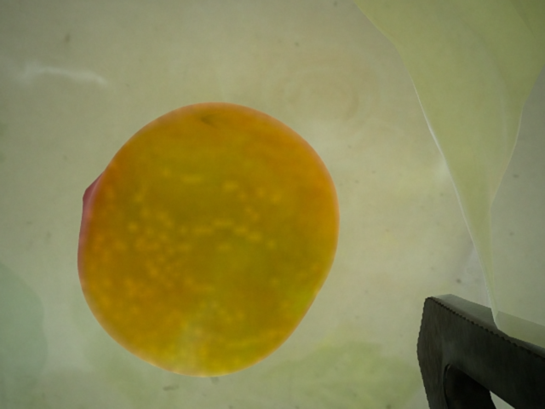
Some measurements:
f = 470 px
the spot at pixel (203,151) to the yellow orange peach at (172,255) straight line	2.1 cm
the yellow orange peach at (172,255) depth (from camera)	8.8 cm
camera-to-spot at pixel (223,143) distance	9.5 cm
